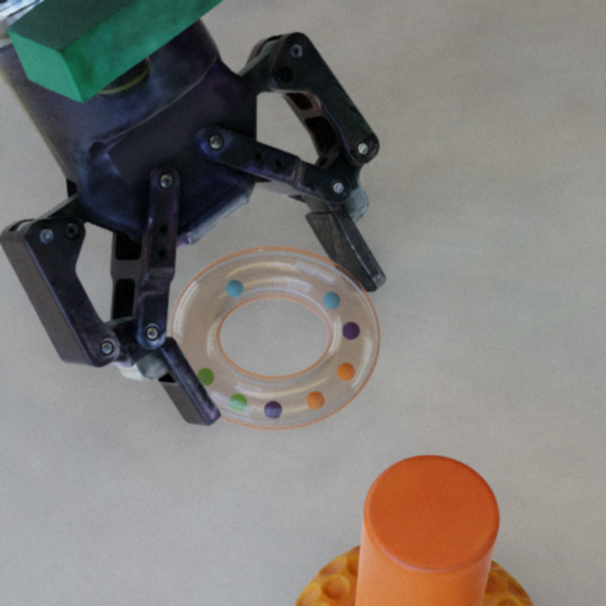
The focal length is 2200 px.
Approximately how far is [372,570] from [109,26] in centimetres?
19.8

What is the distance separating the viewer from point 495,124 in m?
0.97

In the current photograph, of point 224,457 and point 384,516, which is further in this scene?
point 224,457

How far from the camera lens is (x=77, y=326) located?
31.78 inches

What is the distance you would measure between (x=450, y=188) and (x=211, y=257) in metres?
0.11

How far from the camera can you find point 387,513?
2.123ft

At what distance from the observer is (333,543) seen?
0.86 m

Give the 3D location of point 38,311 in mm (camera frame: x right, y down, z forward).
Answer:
(-99, 3, 824)

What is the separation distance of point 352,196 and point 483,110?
12.8 centimetres

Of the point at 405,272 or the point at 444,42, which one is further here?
the point at 444,42

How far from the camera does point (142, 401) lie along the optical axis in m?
0.89

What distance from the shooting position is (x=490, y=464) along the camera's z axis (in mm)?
878

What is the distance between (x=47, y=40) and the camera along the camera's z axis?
2.340 ft

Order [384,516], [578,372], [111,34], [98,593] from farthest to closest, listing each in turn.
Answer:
1. [578,372]
2. [98,593]
3. [111,34]
4. [384,516]

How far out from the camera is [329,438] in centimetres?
88.2

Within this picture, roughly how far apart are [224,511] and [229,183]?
0.13m

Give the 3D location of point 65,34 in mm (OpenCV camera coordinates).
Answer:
(-77, -87, 712)
